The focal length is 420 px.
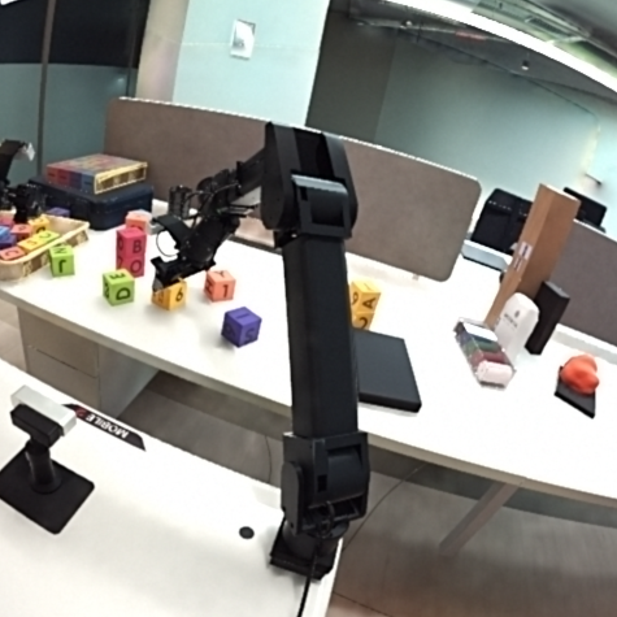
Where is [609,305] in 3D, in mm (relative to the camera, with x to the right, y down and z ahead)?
(984, -4, 1120)

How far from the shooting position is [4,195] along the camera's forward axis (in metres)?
0.489

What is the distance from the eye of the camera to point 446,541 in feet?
4.028

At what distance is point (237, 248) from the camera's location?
1.105 metres

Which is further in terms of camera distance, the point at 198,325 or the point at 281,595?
the point at 198,325

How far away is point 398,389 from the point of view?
0.693m

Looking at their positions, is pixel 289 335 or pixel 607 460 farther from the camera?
pixel 607 460

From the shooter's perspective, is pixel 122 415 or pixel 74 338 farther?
pixel 122 415

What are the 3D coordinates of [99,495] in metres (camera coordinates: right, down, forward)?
(-0.231, 0.216, 0.399)

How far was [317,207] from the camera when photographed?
1.281ft

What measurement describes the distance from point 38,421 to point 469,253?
159.3 centimetres

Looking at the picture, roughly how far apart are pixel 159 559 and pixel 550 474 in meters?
0.633

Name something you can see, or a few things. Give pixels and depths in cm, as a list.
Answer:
- tall carton (538, 233): 90.2 cm

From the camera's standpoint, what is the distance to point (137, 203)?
42.96 inches

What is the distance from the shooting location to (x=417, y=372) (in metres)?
0.798

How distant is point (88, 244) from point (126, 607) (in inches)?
33.68

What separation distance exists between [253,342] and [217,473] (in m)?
0.301

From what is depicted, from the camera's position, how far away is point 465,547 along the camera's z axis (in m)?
1.269
